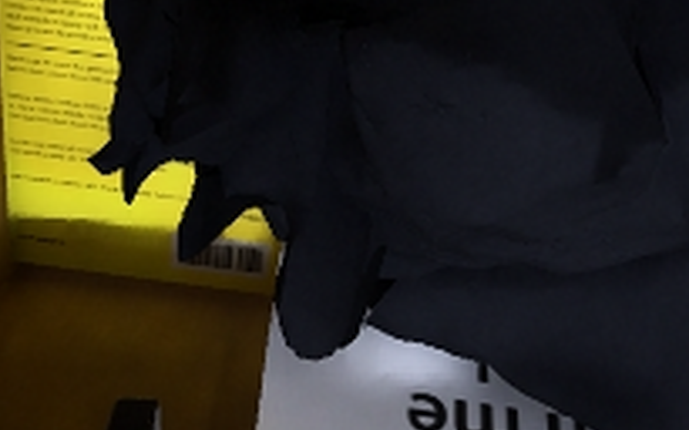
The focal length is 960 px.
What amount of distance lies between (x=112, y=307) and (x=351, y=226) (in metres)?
0.217

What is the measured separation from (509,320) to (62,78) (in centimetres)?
23.7

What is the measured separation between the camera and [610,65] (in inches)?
8.66

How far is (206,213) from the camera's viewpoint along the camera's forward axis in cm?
31.2

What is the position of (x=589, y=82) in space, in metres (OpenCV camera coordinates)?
(0.055, -0.029, 0.222)

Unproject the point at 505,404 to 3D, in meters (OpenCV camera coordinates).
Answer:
(0.058, 0.069, 0.346)

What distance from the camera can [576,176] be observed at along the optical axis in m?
0.239

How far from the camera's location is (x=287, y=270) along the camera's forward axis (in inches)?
10.93

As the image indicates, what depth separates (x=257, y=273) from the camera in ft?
1.579

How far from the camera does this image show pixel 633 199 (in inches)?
10.24

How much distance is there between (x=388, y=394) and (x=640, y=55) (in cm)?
15.7

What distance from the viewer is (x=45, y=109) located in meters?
0.447

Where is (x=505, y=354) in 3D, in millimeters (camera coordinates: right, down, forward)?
(56, 49, 336)

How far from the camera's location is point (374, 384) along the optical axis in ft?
1.129

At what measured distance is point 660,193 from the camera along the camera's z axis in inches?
10.19
